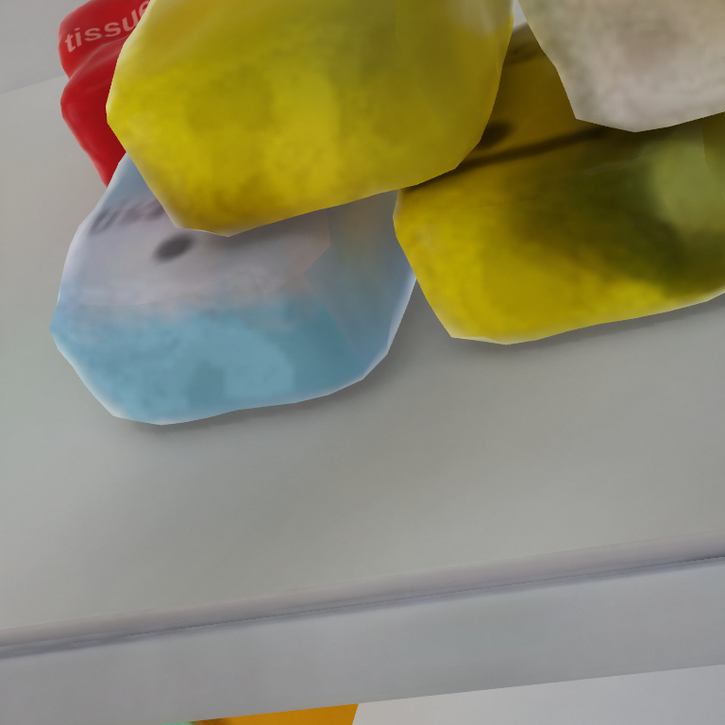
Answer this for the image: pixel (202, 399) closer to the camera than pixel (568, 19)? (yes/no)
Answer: no
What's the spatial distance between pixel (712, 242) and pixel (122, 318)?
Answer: around 0.183 m
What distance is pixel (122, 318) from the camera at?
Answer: around 0.616 m
